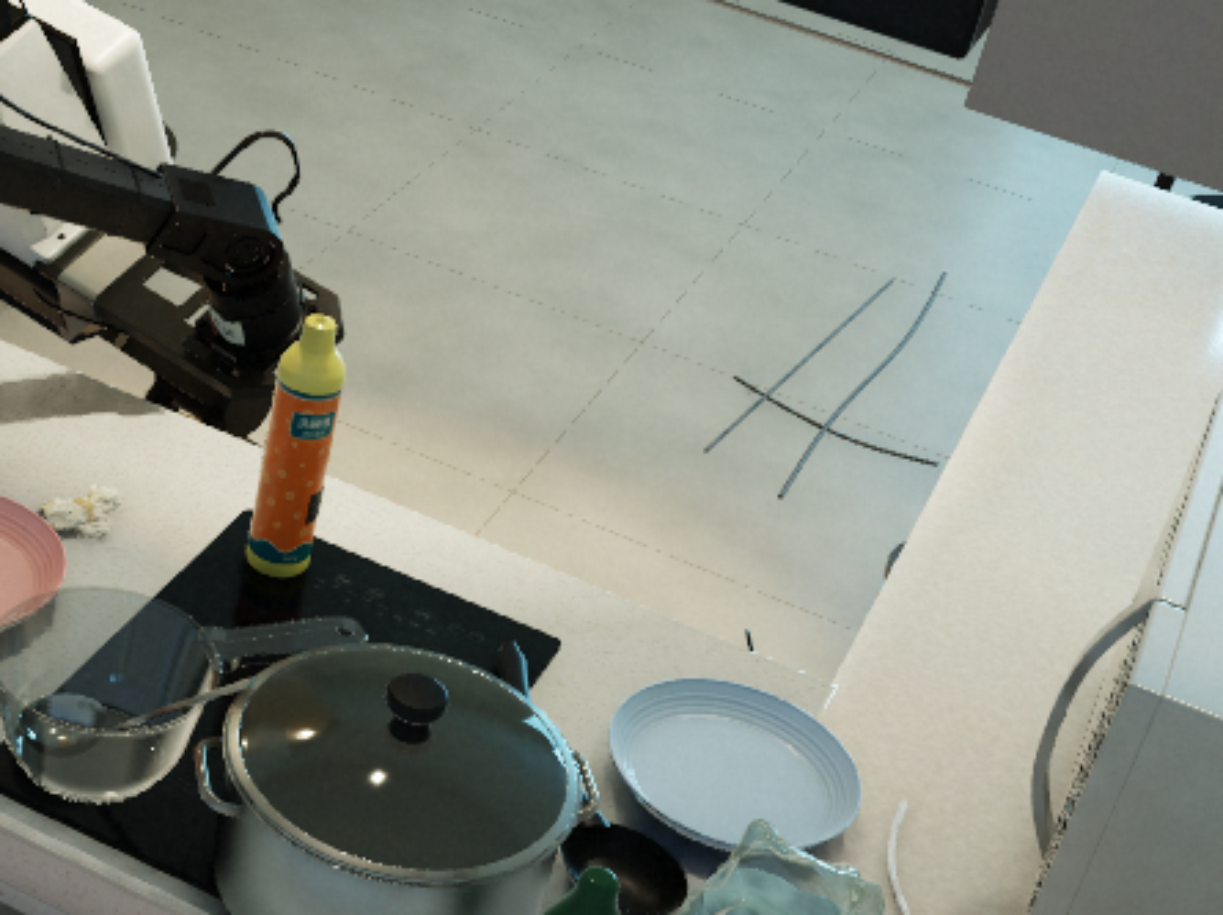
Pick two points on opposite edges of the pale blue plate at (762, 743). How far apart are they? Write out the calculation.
Real size ≈ 19.8 cm
Edges: (610, 726), (859, 809)
Size in the image = √((859 - 610)² + (809 - 726)²) = 262 px
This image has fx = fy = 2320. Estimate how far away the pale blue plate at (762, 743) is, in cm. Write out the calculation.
Depth = focal length · real size / size in the image = 2320 · 19.8 / 262 = 175.3 cm
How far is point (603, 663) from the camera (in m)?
1.910
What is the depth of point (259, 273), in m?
2.140
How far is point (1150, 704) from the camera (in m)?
1.503
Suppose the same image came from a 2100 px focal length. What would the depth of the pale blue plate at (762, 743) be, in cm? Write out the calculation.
Depth = focal length · real size / size in the image = 2100 · 19.8 / 262 = 158.7 cm
